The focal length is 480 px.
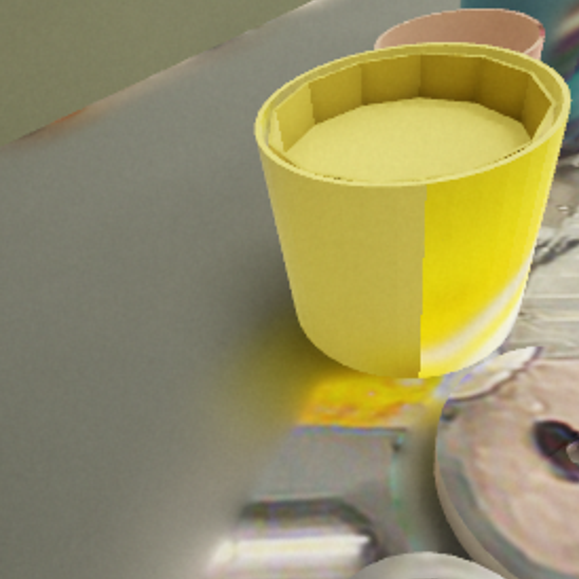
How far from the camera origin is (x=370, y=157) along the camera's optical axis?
189 millimetres

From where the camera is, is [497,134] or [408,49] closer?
[497,134]

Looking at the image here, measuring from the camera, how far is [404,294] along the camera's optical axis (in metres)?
0.16

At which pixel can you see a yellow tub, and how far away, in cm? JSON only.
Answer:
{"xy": [379, 322], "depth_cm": 17.4}

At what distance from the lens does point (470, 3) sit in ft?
0.96

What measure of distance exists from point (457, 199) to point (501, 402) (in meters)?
0.07

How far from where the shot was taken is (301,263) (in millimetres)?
181

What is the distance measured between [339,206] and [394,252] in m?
0.02

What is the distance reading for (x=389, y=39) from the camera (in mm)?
261

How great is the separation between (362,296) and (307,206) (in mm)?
37

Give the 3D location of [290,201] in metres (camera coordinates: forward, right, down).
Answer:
(0.163, 0.002, -0.027)

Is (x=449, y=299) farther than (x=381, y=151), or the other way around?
(x=381, y=151)

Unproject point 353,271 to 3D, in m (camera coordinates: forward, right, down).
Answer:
(0.162, 0.023, -0.005)

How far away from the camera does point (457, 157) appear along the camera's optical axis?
0.585 feet

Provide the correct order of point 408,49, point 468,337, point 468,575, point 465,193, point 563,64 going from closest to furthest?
point 468,575
point 465,193
point 468,337
point 408,49
point 563,64

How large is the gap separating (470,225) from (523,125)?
67 millimetres

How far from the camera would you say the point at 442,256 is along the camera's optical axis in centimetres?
15.1

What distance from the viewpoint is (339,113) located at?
0.22 m
